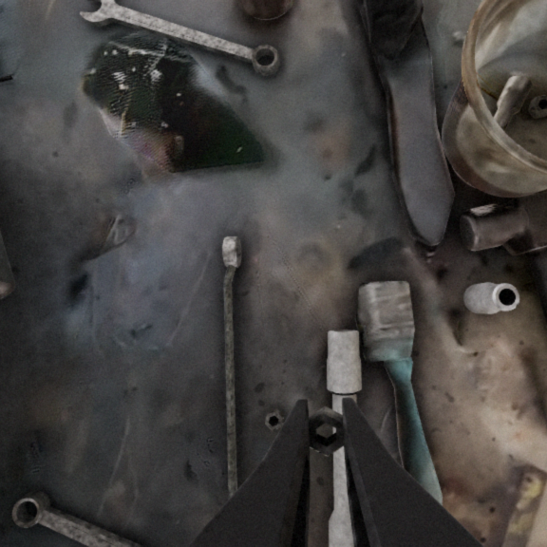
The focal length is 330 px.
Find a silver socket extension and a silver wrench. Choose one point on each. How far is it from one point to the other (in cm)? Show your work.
Silver socket extension: at (348, 351), depth ≈ 20.7 cm
Silver wrench: at (145, 23), depth ≈ 24.4 cm
Offset across the image ≈ 27.7 cm
Depth offset = 24.4 - 20.7 = 3.7 cm
Straight-line distance = √(offset across the image² + depth offset²) = √(27.7² + 3.7²) = 27.9 cm
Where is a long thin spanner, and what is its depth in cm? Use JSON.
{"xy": [232, 257], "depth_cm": 21.4}
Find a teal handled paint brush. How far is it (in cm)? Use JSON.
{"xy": [373, 318], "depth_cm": 21.9}
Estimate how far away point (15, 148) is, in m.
0.240
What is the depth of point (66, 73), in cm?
24.7
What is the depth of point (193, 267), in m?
0.233
